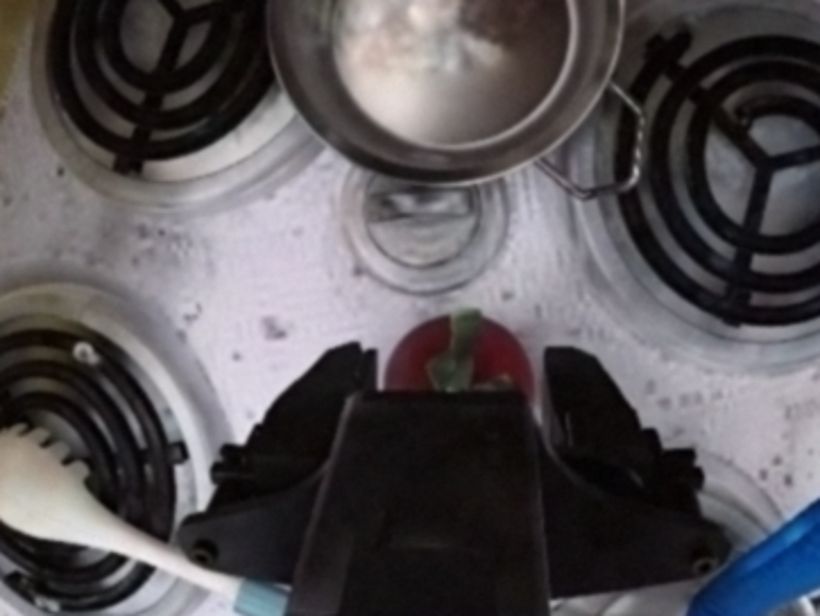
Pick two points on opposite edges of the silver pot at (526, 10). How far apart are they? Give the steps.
Real span ≈ 10.0 cm
Edges: (267, 26), (625, 19)
Span in pixels = √((625 - 267)² + (26 - 19)²) = 358 px
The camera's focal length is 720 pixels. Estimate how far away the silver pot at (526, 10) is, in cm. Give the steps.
Depth = focal length · real span / span in pixels = 720 · 10.0 / 358 = 20.1 cm
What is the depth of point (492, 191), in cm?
22.4
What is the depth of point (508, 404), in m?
0.104
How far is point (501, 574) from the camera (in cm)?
7.2
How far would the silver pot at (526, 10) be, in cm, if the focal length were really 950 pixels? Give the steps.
Depth = focal length · real span / span in pixels = 950 · 10.0 / 358 = 26.5 cm
